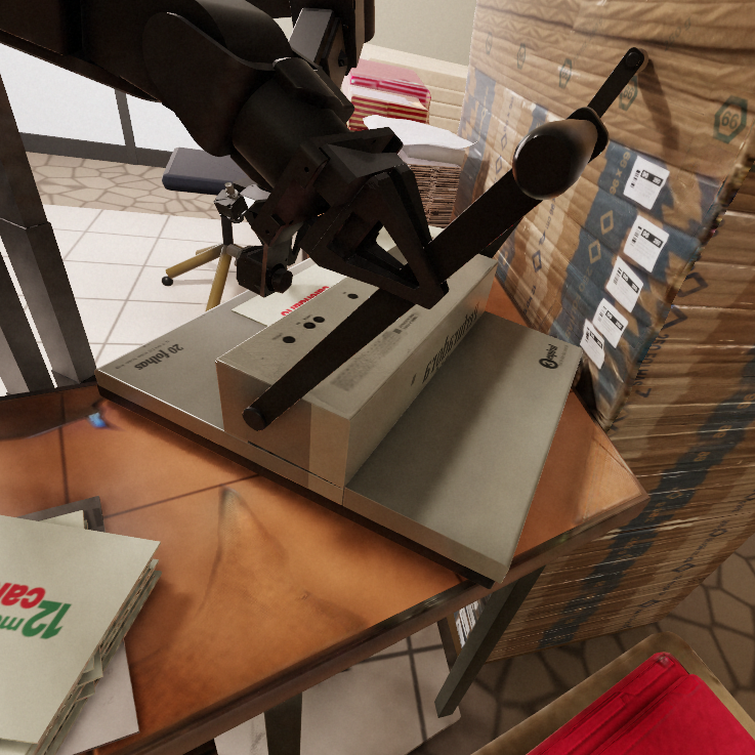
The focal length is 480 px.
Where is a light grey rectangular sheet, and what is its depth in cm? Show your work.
Pixel: (113, 711)
Endpoints: (87, 701), (140, 732)
Span in the image = sqrt((140 - 87)^2 + (732 - 701)^2) = 61 px
Physical span: about 4.5 cm
Distance from the camera = focal length * physical span / span in the image = 480 * 4.5 / 61 = 35.4 cm
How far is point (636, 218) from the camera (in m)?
0.620
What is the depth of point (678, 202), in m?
0.554
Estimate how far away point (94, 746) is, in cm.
31.8
